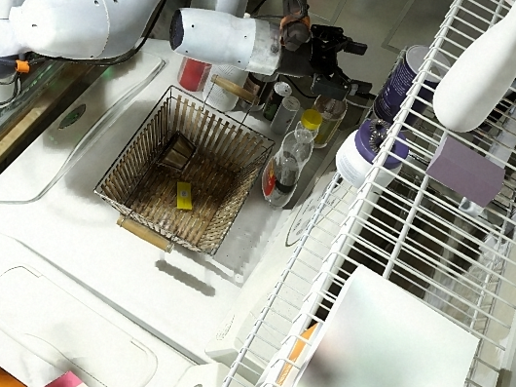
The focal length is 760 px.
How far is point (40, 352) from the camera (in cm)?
129.2
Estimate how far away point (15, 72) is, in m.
1.150
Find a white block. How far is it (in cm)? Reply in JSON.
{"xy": [391, 350], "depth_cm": 63.1}
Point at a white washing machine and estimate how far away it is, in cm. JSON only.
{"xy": [100, 346], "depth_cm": 132.6}
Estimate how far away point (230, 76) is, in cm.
162.2
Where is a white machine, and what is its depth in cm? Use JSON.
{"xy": [19, 177], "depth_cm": 155.3}
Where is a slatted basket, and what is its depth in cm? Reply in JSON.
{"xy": [253, 99], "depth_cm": 159.2}
